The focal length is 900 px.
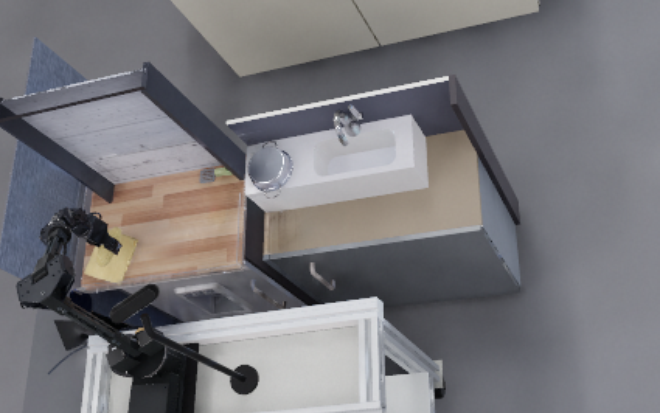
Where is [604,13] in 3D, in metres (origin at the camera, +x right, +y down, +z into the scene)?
(0.727, -0.512, 2.398)

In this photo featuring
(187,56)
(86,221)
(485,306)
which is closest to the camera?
(86,221)

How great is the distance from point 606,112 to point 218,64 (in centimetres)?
120.1

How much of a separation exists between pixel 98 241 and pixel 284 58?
959 millimetres

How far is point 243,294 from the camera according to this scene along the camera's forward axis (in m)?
2.108

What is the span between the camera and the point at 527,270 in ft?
7.243

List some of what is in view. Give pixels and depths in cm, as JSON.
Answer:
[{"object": "silver pot", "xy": [274, 162], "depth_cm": 191.4}, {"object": "cabinet component", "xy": [430, 263], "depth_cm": 200.9}]

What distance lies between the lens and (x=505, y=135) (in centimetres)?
236.8

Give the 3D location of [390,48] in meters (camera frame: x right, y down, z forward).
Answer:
(0.175, -0.456, 2.611)

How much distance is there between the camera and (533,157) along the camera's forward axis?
2316 mm

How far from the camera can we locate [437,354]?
7.255 ft

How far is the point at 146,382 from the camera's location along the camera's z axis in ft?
5.884

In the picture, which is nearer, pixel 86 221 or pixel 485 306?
pixel 86 221

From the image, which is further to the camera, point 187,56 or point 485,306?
point 187,56

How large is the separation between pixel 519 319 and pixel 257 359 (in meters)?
0.689

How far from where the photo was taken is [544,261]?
220.1 cm

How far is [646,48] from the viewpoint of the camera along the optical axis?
2.314 metres

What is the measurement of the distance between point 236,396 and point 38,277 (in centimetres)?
48.2
